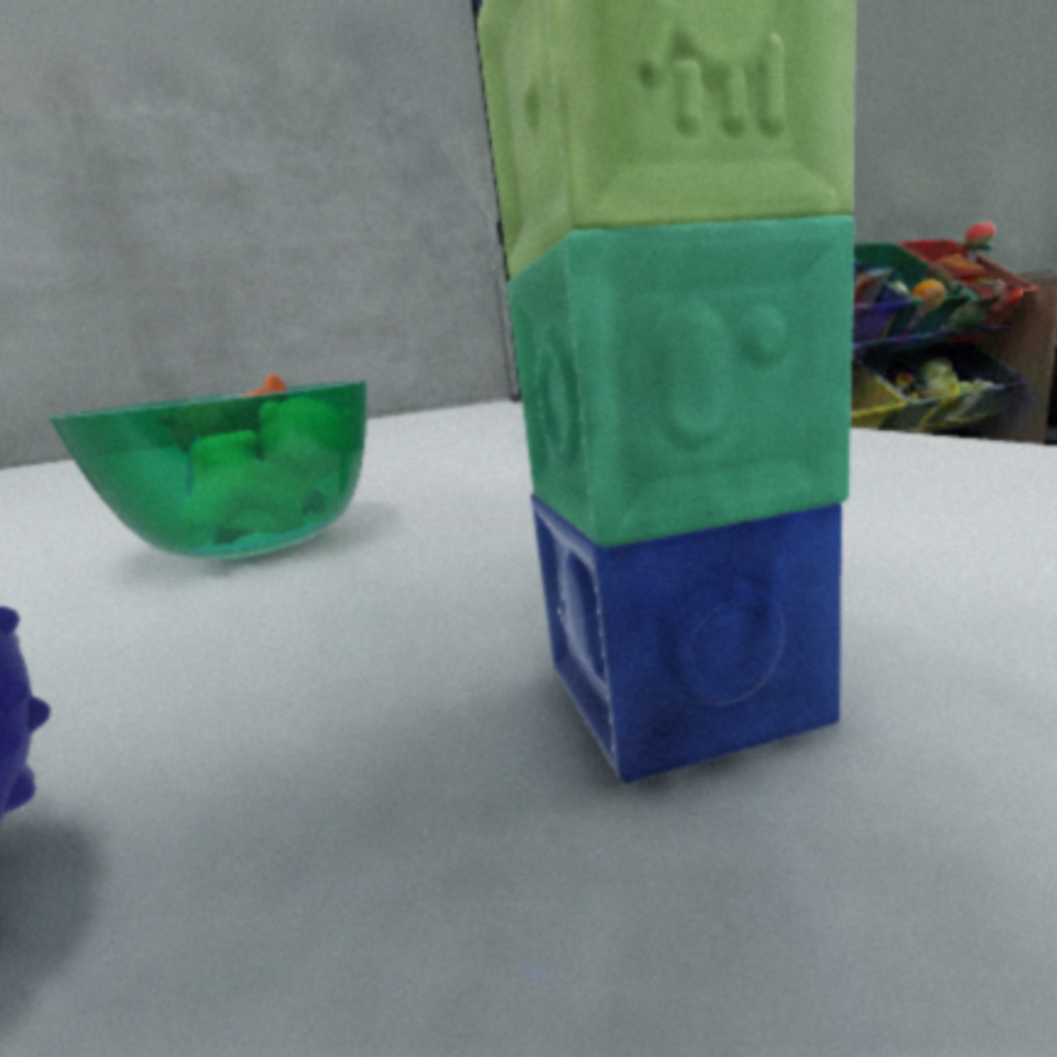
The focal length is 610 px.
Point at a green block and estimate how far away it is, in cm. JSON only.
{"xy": [749, 365], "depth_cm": 11.2}
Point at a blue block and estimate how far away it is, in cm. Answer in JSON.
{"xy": [669, 644], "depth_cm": 12.3}
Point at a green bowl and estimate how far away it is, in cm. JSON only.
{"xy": [165, 456], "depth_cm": 26.7}
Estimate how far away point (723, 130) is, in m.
0.10
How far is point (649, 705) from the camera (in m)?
0.12
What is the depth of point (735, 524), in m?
0.12
